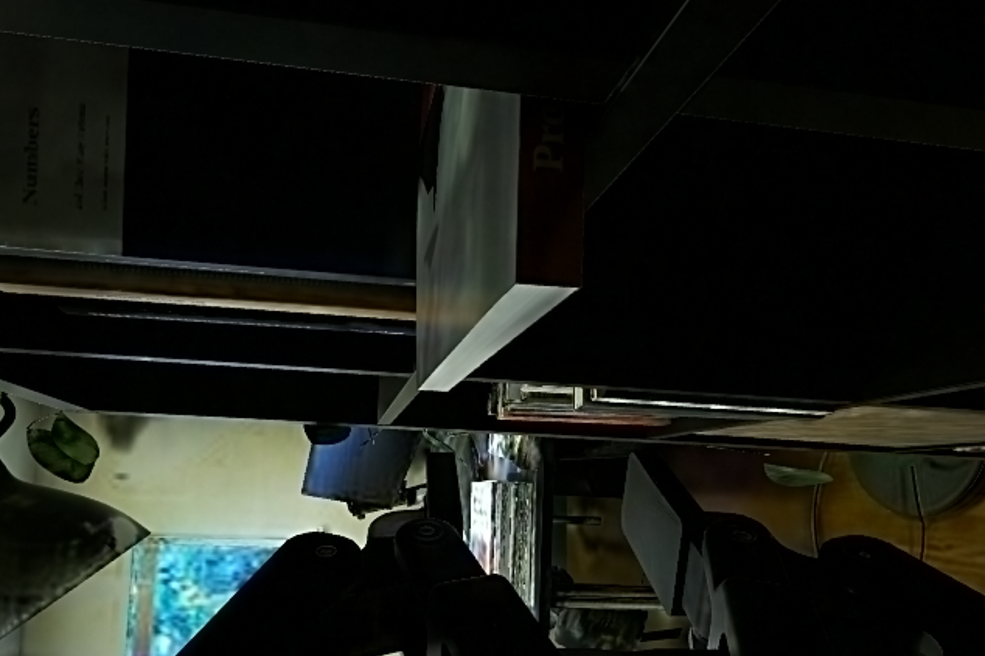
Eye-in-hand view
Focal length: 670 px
How distant is pixel (473, 230) from the gripper fingertips (centimetres)?
Answer: 8.1
State the lateral offset of pixel (623, 117) with respect to the gripper tips. Measure in centimetres. Positive means left.
Answer: -1.5
Tell me how far the end effector's fingertips are from pixel (626, 188). Measure in centimetres.
Answer: 41.9
Still short of pixel (623, 117) after the jaws advance 2.5 cm straight ahead?
Answer: Nope
In the wrist-mounted camera's frame, is an up or a down shift needed to point at pixel (623, 117)?
Answer: up
